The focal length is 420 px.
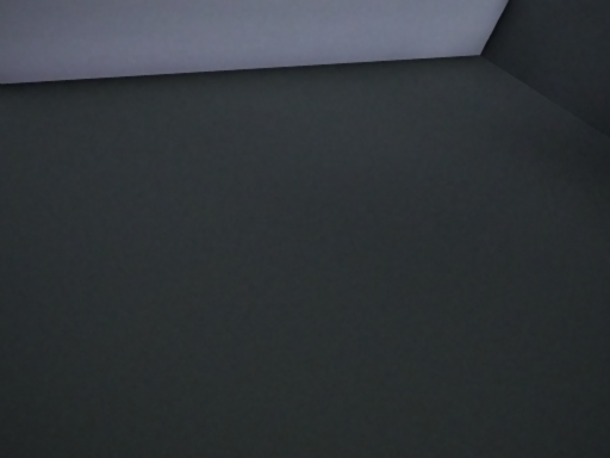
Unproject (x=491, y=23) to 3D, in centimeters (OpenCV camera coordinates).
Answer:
(13.6, -15.0, 30.3)

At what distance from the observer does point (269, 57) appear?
0.729ft

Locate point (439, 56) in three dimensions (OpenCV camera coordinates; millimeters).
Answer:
(96, -123, 298)

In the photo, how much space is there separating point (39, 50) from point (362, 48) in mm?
171

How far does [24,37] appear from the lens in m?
0.158

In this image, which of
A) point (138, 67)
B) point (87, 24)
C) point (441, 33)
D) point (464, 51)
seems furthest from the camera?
point (464, 51)

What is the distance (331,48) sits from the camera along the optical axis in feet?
0.788

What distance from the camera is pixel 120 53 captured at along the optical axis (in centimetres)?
18.0

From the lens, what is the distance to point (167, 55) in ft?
0.629

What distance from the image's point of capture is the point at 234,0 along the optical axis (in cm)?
19.1

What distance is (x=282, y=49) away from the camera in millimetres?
223

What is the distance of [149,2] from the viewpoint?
17.2 centimetres

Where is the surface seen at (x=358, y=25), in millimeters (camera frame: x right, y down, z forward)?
(30, -117, 239)

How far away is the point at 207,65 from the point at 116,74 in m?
0.043

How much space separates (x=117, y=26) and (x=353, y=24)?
0.128 meters

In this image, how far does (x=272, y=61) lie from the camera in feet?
0.737

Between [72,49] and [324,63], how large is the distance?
0.133 m

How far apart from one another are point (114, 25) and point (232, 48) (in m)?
0.056

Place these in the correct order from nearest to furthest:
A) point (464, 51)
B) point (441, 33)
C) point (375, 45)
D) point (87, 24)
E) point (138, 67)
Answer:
point (87, 24), point (138, 67), point (375, 45), point (441, 33), point (464, 51)

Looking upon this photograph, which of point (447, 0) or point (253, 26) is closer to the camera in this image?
point (253, 26)

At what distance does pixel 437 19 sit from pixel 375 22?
5.4cm

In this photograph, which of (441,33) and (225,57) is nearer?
(225,57)

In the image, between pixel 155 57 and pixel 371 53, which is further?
pixel 371 53
